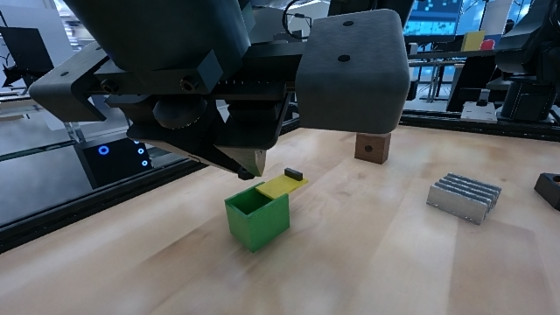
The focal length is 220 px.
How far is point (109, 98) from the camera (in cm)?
10.9
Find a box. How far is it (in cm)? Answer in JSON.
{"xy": [266, 216], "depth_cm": 17.3}
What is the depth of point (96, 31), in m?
0.071
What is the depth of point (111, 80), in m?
0.087
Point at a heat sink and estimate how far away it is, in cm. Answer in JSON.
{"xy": [476, 208], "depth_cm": 18.5}
